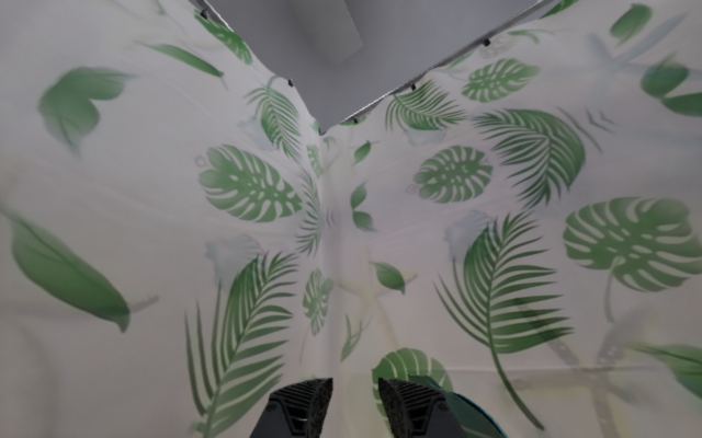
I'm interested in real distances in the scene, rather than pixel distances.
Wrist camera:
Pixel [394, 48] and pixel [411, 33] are 0.14m apart.
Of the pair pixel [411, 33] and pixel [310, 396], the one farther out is pixel [411, 33].
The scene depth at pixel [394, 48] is 1.50m.
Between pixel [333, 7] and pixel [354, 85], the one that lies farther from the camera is pixel [354, 85].
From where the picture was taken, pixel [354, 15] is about 1.32m away.
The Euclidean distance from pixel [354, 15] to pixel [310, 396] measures 1.84m.
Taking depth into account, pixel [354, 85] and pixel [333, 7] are 0.50m apart.
